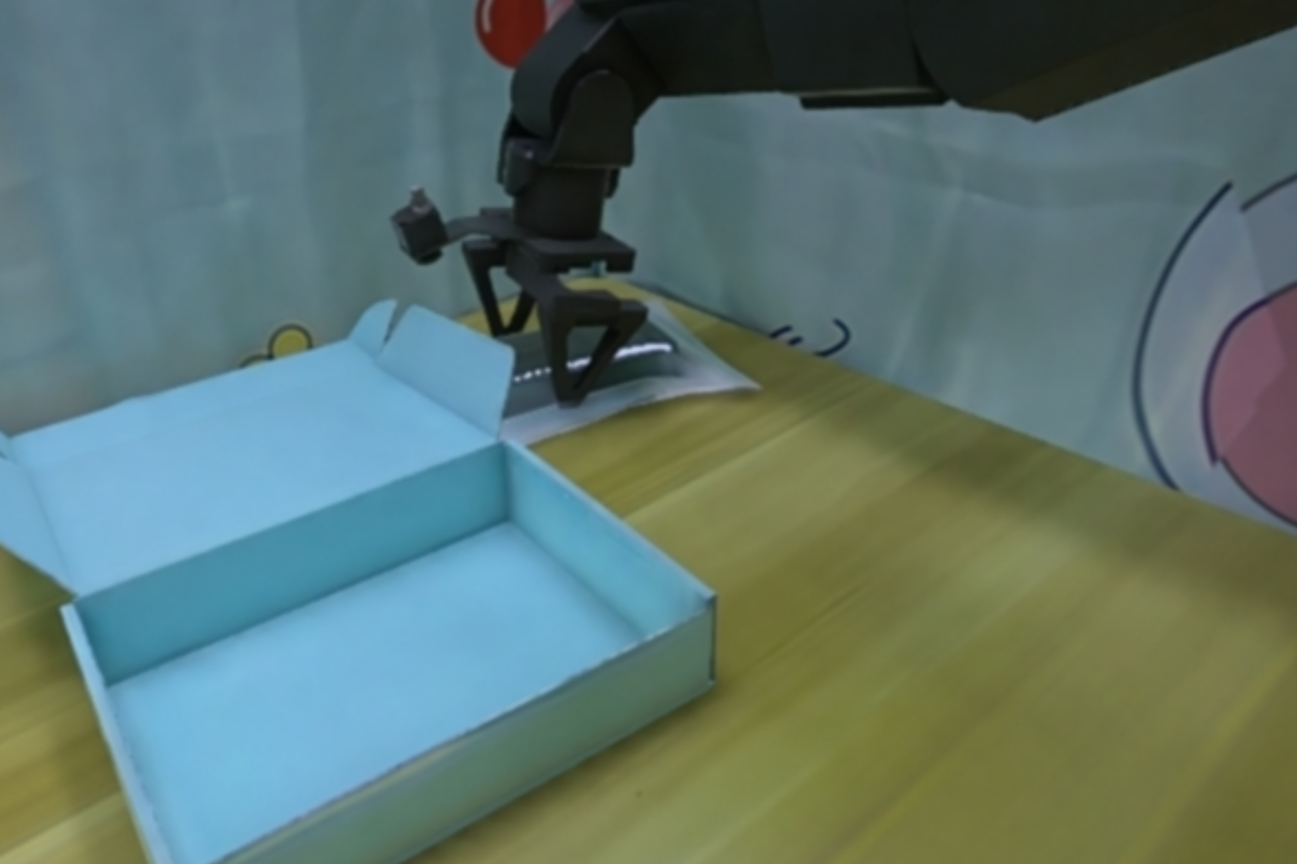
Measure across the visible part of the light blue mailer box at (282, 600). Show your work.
Physical size ~ 22.8 cm
Edges: (88, 692), (556, 472)
Size in the image = sqrt((556 - 88)**2 + (692 - 472)**2) = 517 px
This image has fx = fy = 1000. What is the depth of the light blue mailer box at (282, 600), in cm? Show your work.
Depth = focal length * physical size / size in the image = 1000 * 22.8 / 517 = 44.1 cm
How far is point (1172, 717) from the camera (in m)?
0.393
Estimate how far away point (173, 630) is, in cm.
44.8
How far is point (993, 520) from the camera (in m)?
0.512
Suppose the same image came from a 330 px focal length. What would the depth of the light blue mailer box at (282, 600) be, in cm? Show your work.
Depth = focal length * physical size / size in the image = 330 * 22.8 / 517 = 14.6 cm
